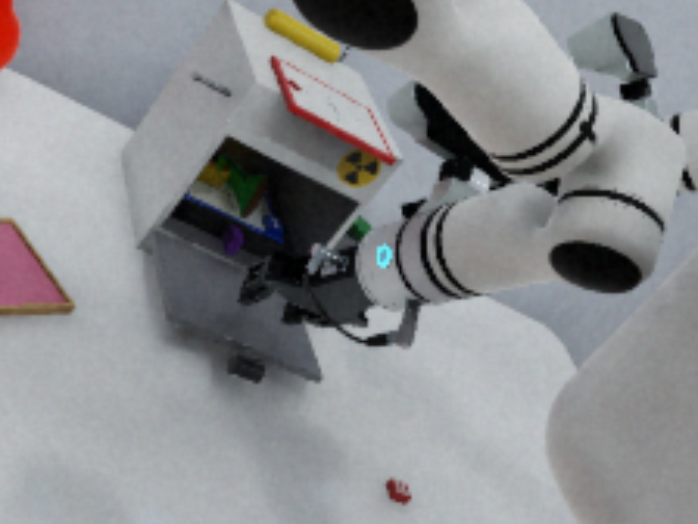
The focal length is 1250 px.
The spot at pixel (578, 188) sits 65.0 cm from the camera.
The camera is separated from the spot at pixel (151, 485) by 77.5 cm.
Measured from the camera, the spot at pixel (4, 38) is 99.7 cm away.
